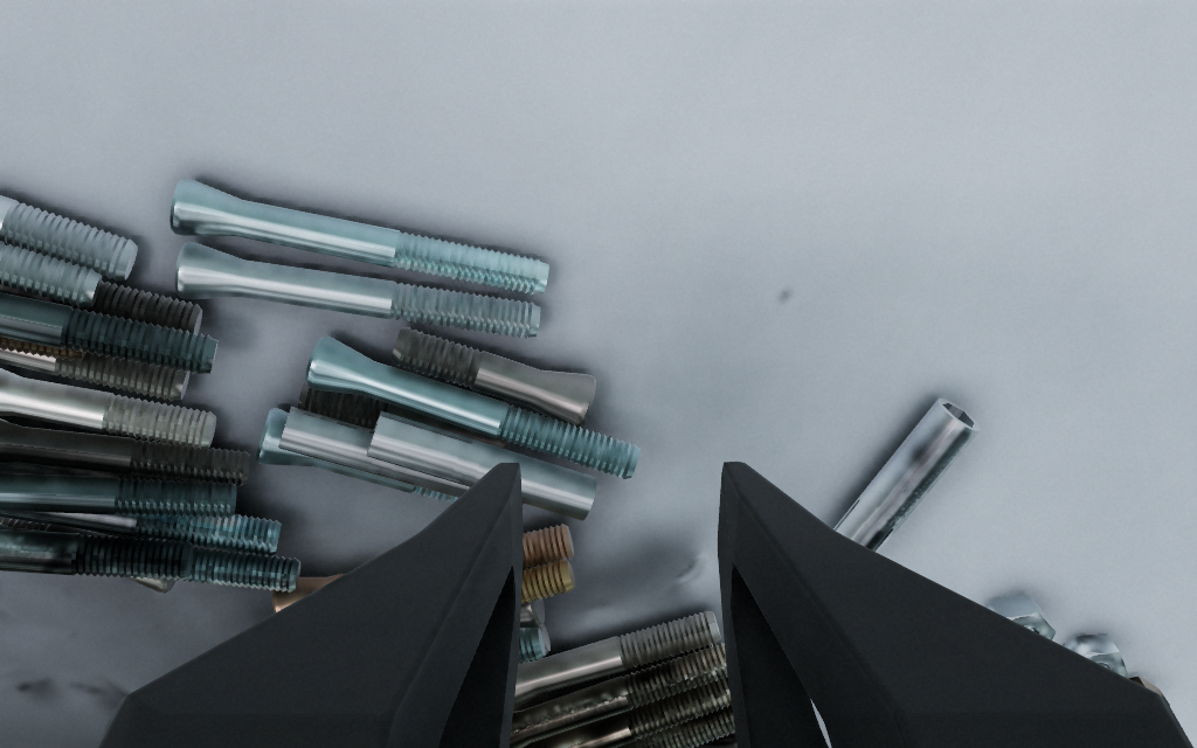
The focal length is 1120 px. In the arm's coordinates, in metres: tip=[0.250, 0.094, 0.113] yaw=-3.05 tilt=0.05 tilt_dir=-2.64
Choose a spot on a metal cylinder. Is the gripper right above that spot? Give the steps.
Metal cylinder: pixel (537, 476)
Going straight down, the gripper lands at: (596, 272)
Offset right in the picture ≈ -0.012 m
Offset up in the picture ≈ -0.034 m
Picture right, in the arm's axes = (cos(yaw), sin(yaw)) = (cos(-3.05), sin(-3.05)) = (-0.996, -0.091)
Picture up, in the arm's axes = (-sin(yaw), cos(yaw)) = (0.091, -0.996)
Move = offset right × picture right + offset up × picture up = -0.012 × (-0.996, -0.091) + (-0.034) × (0.091, -0.996) = (0.009, 0.035) m
Target = tip + move = (0.250, 0.094) + (0.009, 0.035) = (0.259, 0.129) m
Distance to move = √(0.009² + 0.035²) = 0.036 m
Lined up (within 0.02 m)? 0.036 ≥ 0.02, so no
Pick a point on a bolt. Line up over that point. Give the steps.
Bolt: pixel (156, 456)
Going straight down, the gripper lands at: (596, 272)
Offset right in the picture ≈ -0.087 m
Offset up in the picture ≈ -0.033 m
Picture right, in the arm's axes = (cos(yaw), sin(yaw)) = (cos(-3.05), sin(-3.05)) = (-0.996, -0.091)
Picture up, in the arm's axes = (-sin(yaw), cos(yaw)) = (0.091, -0.996)
Move = offset right × picture right + offset up × picture up = -0.087 × (-0.996, -0.091) + (-0.033) × (0.091, -0.996) = (0.084, 0.041) m
Target = tip + move = (0.250, 0.094) + (0.084, 0.041) = (0.334, 0.135) m
Distance to move = √(0.084² + 0.041²) = 0.093 m
Lined up before the move (within 0.02 m)? 0.093 ≥ 0.02, so no
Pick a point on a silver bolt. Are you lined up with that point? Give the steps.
Silver bolt: pixel (495, 316)
Going straight down, the gripper lands at: (596, 272)
Offset right in the picture ≈ -0.020 m
Offset up in the picture ≈ -0.005 m
Picture right, in the arm's axes = (cos(yaw), sin(yaw)) = (cos(-3.05), sin(-3.05)) = (-0.996, -0.091)
Picture up, in the arm's axes = (-sin(yaw), cos(yaw)) = (0.091, -0.996)
Move = offset right × picture right + offset up × picture up = -0.020 × (-0.996, -0.091) + (-0.005) × (0.091, -0.996) = (0.019, 0.007) m
Target = tip + move = (0.250, 0.094) + (0.019, 0.007) = (0.269, 0.101) m
Distance to move = √(0.019² + 0.007²) = 0.02025 m
Lined up (within 0.02 m)? 0.02025 ≥ 0.02, so no
